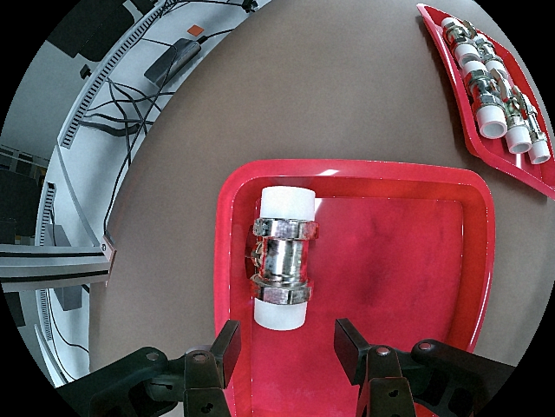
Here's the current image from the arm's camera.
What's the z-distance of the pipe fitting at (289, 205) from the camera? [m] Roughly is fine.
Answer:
0.13 m
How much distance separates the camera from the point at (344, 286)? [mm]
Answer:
157 mm
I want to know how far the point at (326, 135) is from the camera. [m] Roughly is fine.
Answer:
0.18 m
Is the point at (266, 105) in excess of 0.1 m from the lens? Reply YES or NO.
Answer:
YES
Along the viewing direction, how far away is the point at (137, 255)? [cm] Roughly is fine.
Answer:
21 cm
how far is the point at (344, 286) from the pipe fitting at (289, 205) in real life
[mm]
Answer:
91 mm
